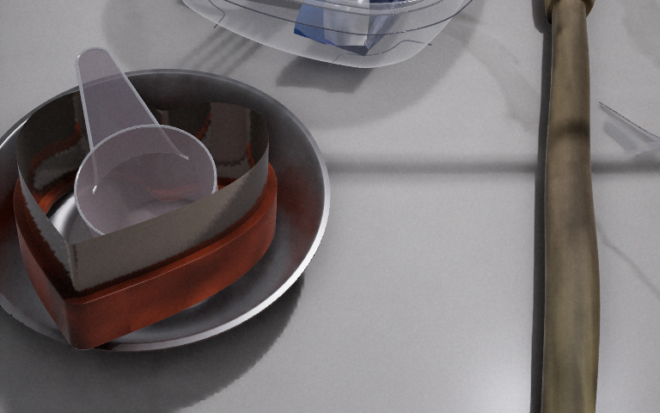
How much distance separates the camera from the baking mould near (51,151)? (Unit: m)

0.333 metres

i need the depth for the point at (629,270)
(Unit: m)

0.335 metres

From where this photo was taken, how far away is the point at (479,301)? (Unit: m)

0.325 metres

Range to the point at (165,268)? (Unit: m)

0.278 metres

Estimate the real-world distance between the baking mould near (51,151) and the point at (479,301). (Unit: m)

0.174 metres

